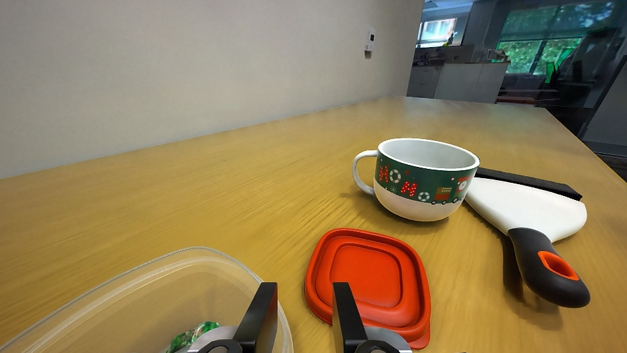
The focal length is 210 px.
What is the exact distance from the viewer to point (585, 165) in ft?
1.575

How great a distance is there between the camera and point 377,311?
170 millimetres

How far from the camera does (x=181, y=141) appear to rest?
0.594 m

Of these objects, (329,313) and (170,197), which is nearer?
(329,313)

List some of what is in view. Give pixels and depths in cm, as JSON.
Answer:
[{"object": "candies", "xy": [177, 343], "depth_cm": 14.0}, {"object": "mug", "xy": [402, 187], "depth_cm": 25.7}, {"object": "white hand brush", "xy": [514, 210], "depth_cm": 26.9}]

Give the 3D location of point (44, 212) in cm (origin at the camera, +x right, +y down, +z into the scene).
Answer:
(-38.2, 5.1, 29.7)

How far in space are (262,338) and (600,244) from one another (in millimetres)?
413

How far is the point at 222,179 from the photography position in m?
0.392

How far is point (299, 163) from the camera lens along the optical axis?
1.532 ft

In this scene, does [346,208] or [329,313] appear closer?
[329,313]

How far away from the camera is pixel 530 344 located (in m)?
0.159

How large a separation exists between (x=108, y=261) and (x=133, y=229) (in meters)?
0.053

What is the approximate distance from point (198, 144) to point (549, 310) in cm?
68.2

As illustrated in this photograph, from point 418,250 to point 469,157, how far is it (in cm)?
14.0

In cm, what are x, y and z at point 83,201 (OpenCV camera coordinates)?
(-35.5, 3.8, 32.4)

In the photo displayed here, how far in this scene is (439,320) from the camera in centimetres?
17.4

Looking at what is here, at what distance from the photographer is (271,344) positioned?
0.078 metres

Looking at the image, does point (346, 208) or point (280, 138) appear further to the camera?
point (280, 138)
